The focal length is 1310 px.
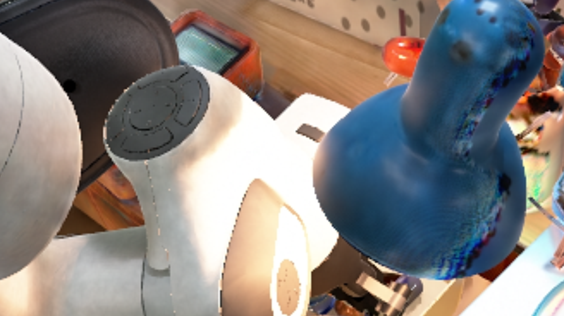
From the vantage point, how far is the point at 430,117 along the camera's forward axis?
654 mm

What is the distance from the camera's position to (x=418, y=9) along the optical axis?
1.11 meters

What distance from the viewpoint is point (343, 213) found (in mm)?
692

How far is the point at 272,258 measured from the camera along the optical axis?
73.5 cm

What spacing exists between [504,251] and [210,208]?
163 millimetres

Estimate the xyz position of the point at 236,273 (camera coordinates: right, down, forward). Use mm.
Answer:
(-25, 64, 725)

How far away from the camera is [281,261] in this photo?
2.451ft

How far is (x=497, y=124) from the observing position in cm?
65.6

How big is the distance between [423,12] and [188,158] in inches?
17.35

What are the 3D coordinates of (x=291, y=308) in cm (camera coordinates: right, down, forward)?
(0.5, 8.6, 75.6)

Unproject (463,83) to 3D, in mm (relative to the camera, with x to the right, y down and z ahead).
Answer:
(87, -36, 628)

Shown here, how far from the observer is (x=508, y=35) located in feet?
2.02

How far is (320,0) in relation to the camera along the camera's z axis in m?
1.18

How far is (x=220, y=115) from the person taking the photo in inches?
29.27
